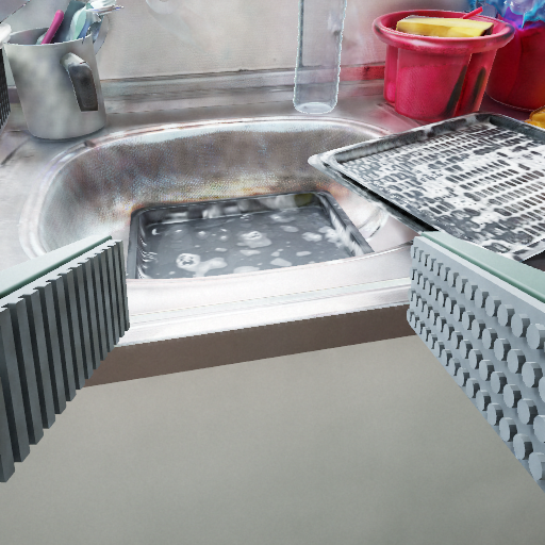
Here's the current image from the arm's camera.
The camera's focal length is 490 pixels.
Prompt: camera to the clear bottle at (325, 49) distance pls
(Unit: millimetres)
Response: 637 mm or so.

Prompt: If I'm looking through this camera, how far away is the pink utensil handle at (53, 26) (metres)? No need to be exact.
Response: That's 0.61 m.

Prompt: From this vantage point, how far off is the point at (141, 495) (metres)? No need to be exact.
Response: The camera is 0.50 m from the point at (141, 495).

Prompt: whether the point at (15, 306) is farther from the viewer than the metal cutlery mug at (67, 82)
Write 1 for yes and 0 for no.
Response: 0

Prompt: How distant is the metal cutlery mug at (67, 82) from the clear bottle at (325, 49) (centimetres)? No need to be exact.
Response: That's roughly 33 cm.

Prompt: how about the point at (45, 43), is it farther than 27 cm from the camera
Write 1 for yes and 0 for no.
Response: 1

